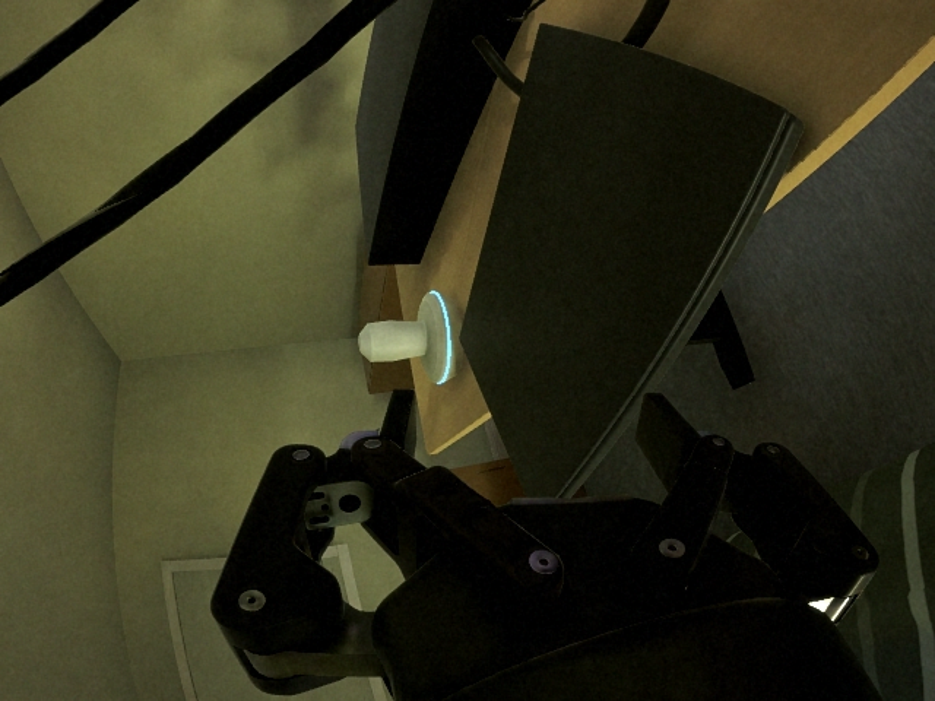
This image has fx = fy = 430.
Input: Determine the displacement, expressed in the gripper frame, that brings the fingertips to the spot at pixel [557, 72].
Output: 1.7 inches to the right; 7.0 inches up; 6.0 inches forward.
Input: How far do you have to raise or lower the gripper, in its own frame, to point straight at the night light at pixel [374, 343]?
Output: 3.5 inches down.
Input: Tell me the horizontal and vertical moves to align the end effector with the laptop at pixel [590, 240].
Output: 2.1 inches to the right; 2.2 inches up.
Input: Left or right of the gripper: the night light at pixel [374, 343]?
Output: Left.
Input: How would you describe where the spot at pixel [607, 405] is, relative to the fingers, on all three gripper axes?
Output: 2.5 inches to the right; 1.5 inches down; 2.9 inches forward.
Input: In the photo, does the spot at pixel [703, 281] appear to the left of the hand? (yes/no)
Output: No.
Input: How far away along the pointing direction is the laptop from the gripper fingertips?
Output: 4.2 inches.
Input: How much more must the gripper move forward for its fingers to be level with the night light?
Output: 13.9 inches.
